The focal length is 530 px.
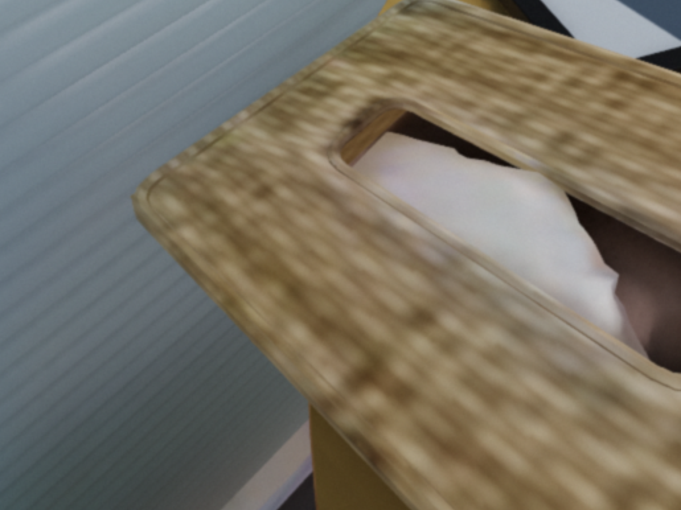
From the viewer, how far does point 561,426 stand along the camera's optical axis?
3.98 inches

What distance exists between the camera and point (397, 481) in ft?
0.331

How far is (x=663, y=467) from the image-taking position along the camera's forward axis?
0.095m

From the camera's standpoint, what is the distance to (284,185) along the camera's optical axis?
0.141 meters

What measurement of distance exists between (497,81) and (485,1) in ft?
0.669

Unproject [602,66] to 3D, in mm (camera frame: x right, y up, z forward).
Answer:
(79, 57, 142)

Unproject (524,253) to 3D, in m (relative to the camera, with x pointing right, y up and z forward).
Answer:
(0.044, 0.004, 0.121)

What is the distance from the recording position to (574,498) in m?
0.096

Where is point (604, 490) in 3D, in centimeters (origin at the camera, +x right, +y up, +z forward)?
(4.5, -3.5, 9.5)

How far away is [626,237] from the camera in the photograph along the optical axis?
0.438 ft

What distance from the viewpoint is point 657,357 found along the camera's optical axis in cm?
12.0

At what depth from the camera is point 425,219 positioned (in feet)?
0.414

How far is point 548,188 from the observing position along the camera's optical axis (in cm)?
12.5
